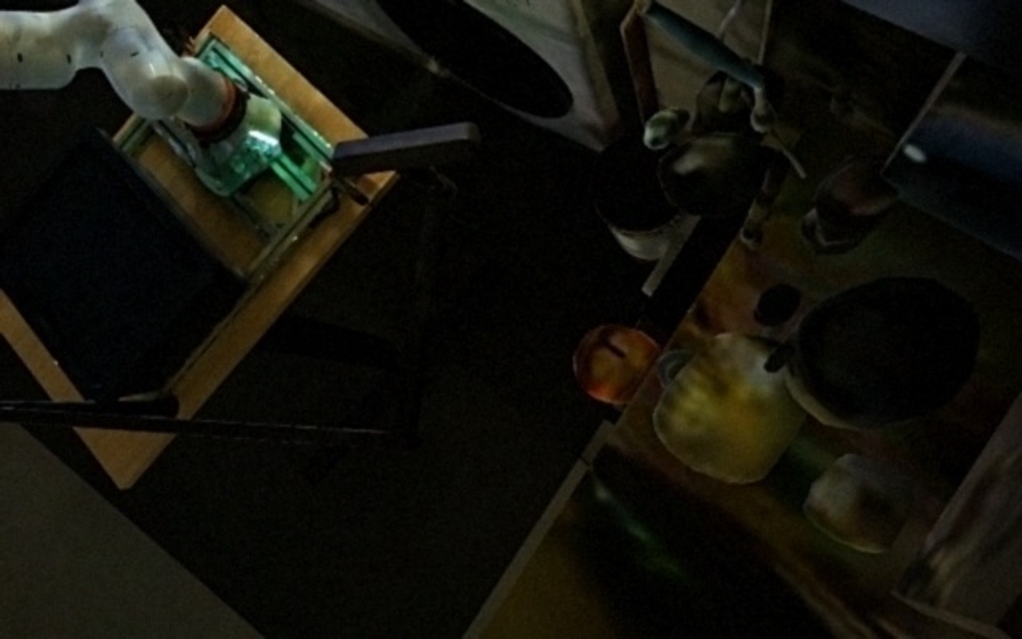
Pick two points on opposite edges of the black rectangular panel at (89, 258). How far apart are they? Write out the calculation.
Physical span ≈ 47.2 cm
Opposite edges: (24, 193), (188, 356)
Span in pixels = sqrt((188 - 24)^2 + (356 - 193)^2) = 231 px
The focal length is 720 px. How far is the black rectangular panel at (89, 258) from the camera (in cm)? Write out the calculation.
Depth = focal length * physical span / span in pixels = 720 * 47.2 / 231 = 147.1 cm
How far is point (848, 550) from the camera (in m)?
1.044
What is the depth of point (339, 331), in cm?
184.4
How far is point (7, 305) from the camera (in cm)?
168.7
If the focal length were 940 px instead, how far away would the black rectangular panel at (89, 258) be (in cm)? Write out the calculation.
Depth = focal length * physical span / span in pixels = 940 * 47.2 / 231 = 192.1 cm
